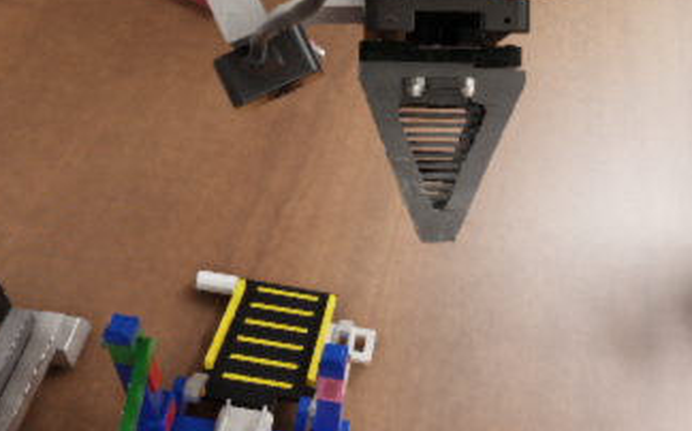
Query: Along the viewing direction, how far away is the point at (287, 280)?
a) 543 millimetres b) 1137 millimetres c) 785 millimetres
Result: a)
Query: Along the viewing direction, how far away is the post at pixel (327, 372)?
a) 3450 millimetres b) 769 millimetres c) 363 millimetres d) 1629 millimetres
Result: c)
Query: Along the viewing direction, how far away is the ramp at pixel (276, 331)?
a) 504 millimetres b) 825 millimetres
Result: a)
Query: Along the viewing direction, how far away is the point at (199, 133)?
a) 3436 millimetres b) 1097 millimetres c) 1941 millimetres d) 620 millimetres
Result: d)
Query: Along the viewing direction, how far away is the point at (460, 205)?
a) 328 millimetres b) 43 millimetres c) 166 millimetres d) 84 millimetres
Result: a)
